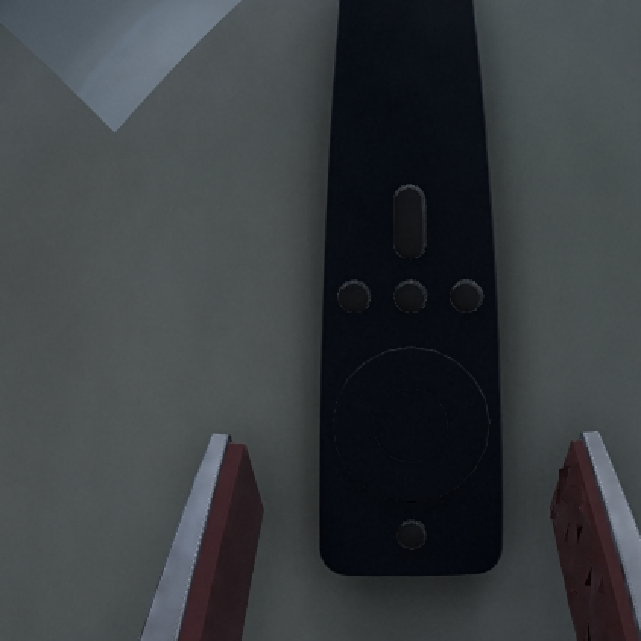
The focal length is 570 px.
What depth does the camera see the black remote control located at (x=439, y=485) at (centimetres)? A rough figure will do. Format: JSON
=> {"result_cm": 11}
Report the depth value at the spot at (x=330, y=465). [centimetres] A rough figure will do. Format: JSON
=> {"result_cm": 11}
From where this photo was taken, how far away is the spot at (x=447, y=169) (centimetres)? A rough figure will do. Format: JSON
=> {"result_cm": 12}
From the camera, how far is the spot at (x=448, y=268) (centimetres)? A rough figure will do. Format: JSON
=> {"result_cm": 12}
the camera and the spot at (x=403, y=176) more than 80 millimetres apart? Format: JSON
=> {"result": true}
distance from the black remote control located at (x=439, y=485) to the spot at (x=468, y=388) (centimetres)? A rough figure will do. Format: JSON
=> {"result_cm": 2}
